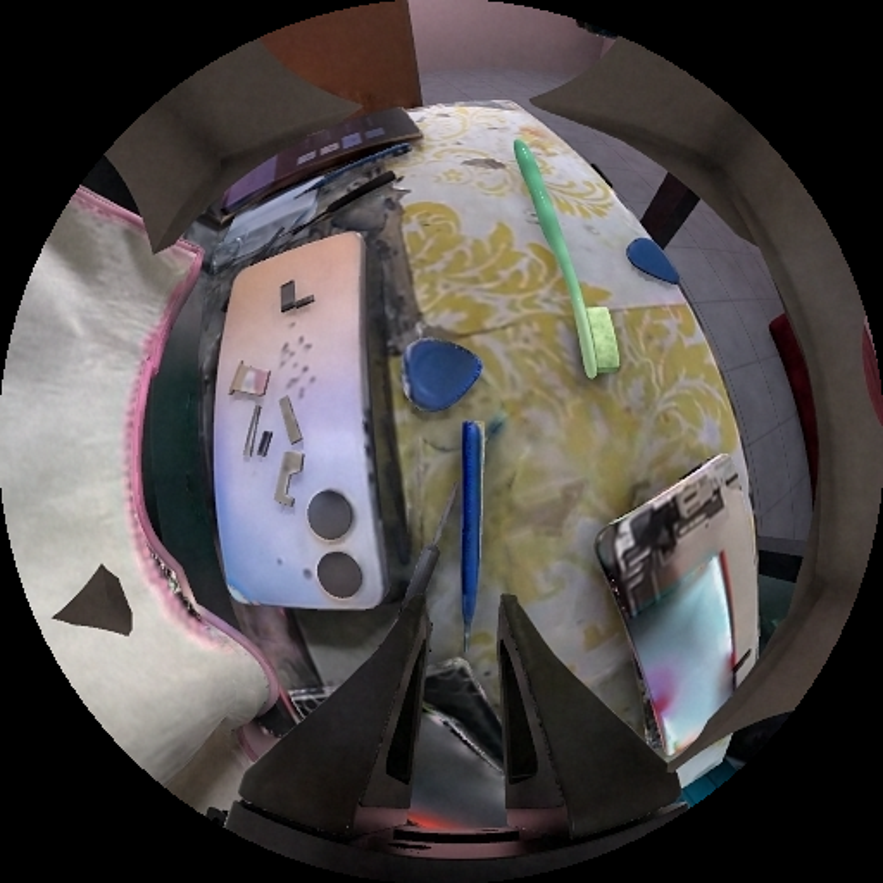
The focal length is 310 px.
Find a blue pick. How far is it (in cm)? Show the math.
Location: (445, 375)
Endpoints: (408, 398), (460, 346)
Apparent size = √((460 − 408)² + (398 − 346)²) = 74 px
Real size ≈ 2.9 cm
Distance = focal length × real size / apparent size = 310 × 2.9 / 74 = 12.1 cm
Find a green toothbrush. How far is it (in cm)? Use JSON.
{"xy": [595, 340], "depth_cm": 10.3}
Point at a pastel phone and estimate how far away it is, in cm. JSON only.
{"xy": [269, 566], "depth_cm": 9.9}
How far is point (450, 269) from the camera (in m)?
0.126
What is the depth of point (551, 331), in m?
0.118
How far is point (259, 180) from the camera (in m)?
0.144
